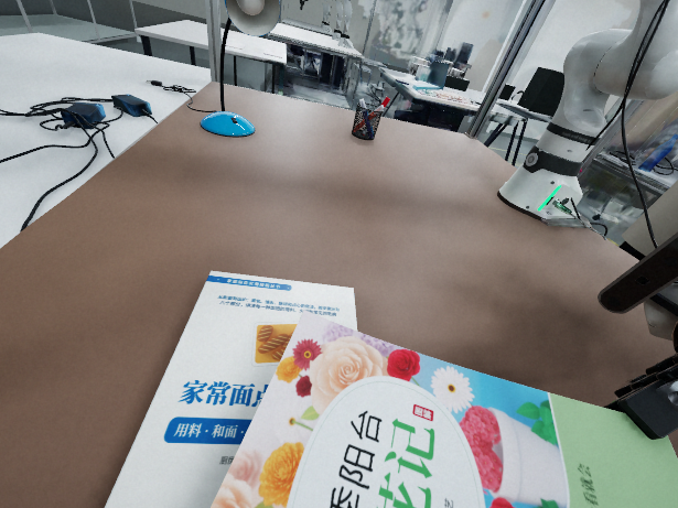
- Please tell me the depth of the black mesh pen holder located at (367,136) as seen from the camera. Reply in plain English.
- From the lens, the black mesh pen holder located at (367,136) is about 96.0 centimeters away.
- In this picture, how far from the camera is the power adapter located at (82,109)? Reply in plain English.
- The power adapter located at (82,109) is at a depth of 60.8 centimeters.
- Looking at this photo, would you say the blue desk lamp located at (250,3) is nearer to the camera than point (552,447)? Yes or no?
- No
